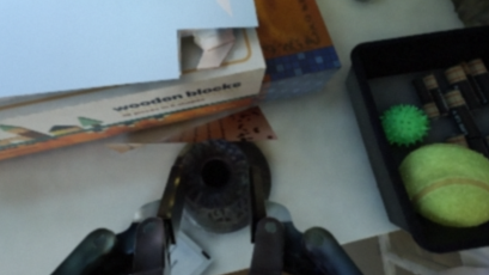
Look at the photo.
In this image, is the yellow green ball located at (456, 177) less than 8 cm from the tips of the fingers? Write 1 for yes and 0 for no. 0
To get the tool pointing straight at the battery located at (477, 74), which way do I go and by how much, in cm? Right: 26.2 cm, then up: 2.3 cm.
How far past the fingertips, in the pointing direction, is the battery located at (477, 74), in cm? 12.2 cm.
